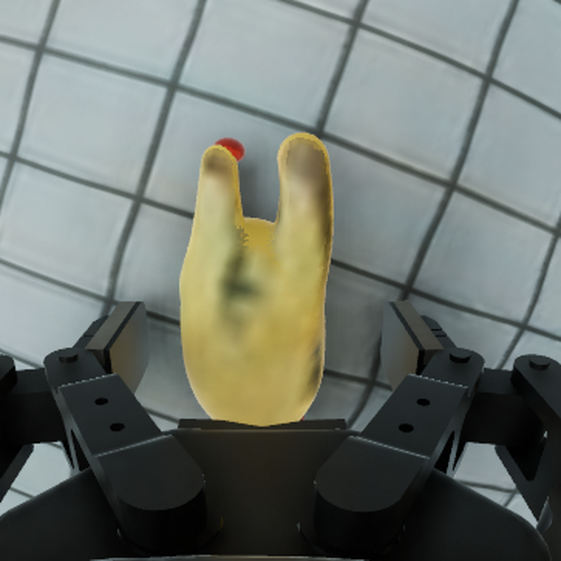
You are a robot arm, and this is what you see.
Say how far the point at (490, 184) is from the point at (51, 82). In cm, please. Roughly is fine.
15
Distance of the point at (51, 82) from the lens, in cm? Roughly is fine.
14
Where along the depth axis is the yellow rubber chicken located at (280, 317), counting from the camera, in cm? Roughly is fine.
13
How far does the camera sit from the point at (354, 251), in cm? Roughly is fine.
16
What's the distance from my viewpoint to the point at (490, 184), in cm? Roughly is fine.
16
Between the point at (217, 2) and the yellow rubber chicken located at (280, 317), what's the distance, in cm? Roughly is fine.
10
